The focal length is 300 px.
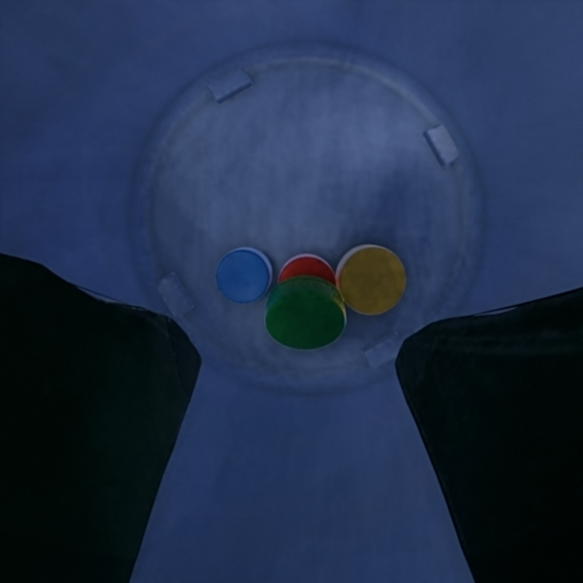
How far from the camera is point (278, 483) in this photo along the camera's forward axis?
0.102 metres

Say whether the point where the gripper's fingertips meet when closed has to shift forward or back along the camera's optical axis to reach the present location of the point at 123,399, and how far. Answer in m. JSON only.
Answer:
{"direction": "back", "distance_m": 0.035}

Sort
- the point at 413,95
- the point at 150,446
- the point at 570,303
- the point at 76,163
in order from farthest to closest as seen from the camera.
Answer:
the point at 413,95
the point at 76,163
the point at 150,446
the point at 570,303

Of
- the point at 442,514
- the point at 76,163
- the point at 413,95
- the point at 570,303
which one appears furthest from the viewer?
the point at 413,95

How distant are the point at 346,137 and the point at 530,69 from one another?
0.105 meters

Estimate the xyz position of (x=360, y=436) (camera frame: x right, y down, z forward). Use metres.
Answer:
(0.032, 0.068, 0.127)

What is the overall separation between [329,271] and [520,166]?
113 millimetres

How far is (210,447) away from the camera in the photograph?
0.111m

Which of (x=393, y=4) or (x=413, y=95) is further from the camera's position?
(x=413, y=95)

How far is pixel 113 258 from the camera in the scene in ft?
0.445

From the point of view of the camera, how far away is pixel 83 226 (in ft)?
0.369

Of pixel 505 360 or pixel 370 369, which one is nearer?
pixel 505 360

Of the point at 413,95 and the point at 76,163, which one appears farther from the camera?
the point at 413,95

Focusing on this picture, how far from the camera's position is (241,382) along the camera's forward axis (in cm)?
16.8

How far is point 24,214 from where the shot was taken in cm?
7.6

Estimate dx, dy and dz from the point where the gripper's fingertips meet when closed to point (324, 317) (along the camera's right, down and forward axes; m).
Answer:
(0.013, 0.005, 0.070)

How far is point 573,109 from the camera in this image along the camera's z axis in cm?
6.0

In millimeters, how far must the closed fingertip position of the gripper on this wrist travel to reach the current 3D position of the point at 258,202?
103

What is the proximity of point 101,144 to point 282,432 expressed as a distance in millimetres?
163

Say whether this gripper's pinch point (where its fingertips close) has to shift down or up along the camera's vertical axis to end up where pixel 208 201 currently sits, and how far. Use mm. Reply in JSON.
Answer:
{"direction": "up", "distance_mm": 59}

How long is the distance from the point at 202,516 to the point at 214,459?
29 mm

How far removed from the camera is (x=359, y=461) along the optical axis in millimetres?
112

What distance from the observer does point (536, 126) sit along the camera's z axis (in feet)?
0.272

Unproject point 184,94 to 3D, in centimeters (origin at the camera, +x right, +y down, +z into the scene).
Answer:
(-6.1, -11.2, 13.7)

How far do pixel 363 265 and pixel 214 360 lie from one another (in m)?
0.100

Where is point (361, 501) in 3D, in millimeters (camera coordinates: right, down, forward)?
(26, 78, 90)

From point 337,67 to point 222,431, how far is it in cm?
20.5
